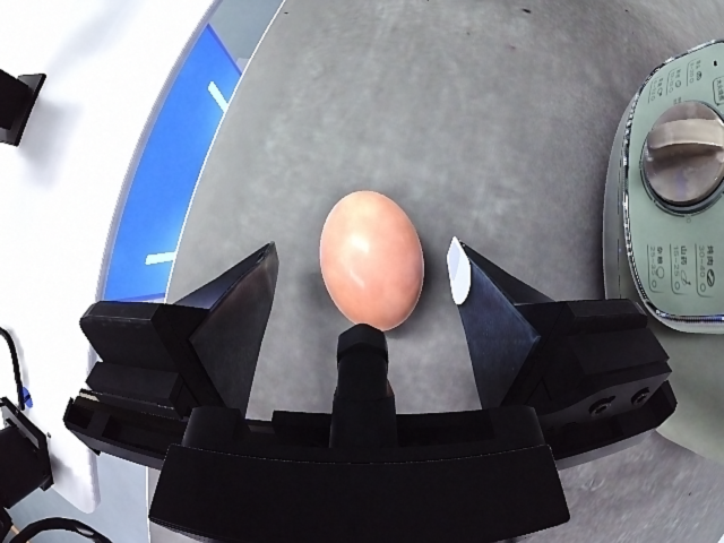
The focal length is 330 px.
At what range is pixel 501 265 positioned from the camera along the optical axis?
155 millimetres

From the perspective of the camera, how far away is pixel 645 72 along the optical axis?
0.149m

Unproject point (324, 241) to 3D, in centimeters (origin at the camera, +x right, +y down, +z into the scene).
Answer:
(-1.5, -1.2, 12.6)

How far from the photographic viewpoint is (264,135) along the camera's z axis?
0.515 ft

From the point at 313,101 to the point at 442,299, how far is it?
0.122 metres

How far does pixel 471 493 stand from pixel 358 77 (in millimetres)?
180

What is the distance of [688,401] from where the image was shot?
79 mm

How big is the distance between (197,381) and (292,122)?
0.134 meters

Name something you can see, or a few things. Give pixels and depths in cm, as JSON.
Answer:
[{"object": "brown egg", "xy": [379, 241], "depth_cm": 11.6}]

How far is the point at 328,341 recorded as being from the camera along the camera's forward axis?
158 mm

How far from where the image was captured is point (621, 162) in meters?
0.115

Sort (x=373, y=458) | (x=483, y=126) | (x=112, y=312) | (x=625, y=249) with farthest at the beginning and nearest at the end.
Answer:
1. (x=483, y=126)
2. (x=625, y=249)
3. (x=112, y=312)
4. (x=373, y=458)

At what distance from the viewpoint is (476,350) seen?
4.16 inches

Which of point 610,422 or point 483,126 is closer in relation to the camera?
point 610,422

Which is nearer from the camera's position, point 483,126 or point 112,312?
point 112,312

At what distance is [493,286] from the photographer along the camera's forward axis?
0.093 meters

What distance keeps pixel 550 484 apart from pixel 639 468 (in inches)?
10.14

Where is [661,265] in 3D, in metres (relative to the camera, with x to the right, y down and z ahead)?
(0.107, -0.002, 0.083)
